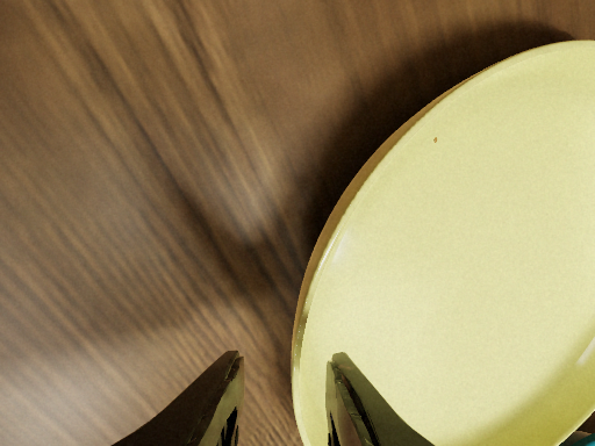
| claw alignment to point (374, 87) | Right: 2.7 centimeters, up: 6.9 centimeters. |
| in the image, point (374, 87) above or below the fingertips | Above. |
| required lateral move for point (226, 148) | Left. |
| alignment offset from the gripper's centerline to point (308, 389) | Right: 0.7 centimeters, down: 3.1 centimeters. |
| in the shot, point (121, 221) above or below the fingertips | Above. |
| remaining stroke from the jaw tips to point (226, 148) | 2.7 centimeters. |
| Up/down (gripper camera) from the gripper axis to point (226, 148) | Up. |
